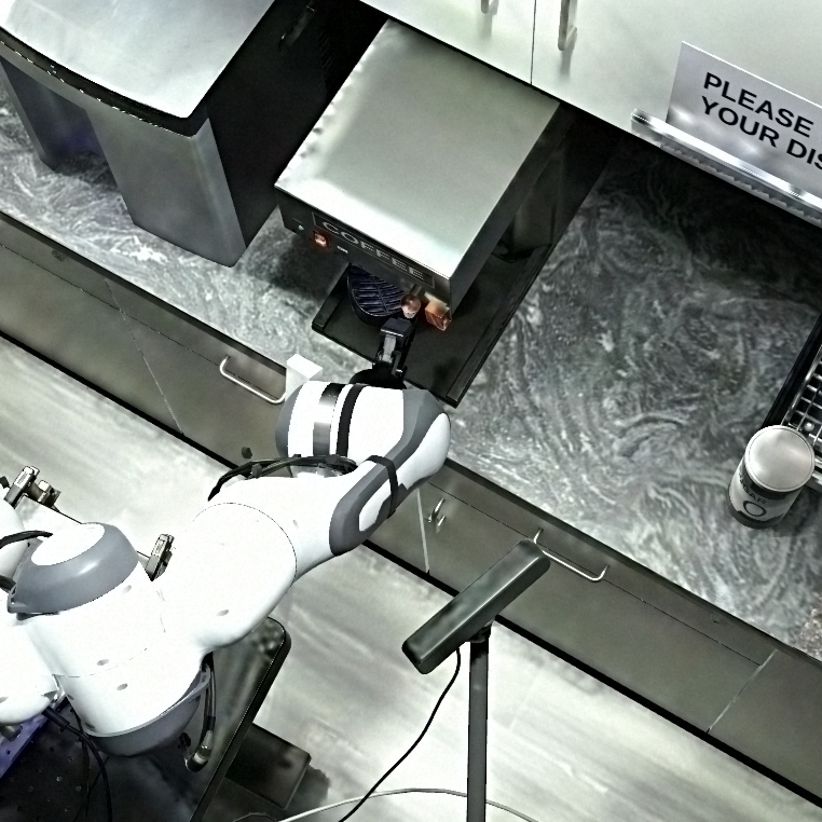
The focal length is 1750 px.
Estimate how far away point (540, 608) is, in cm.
268.3
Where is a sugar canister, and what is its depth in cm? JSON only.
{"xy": [780, 457], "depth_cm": 197.3}
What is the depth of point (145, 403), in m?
2.983
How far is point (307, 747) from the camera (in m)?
2.845
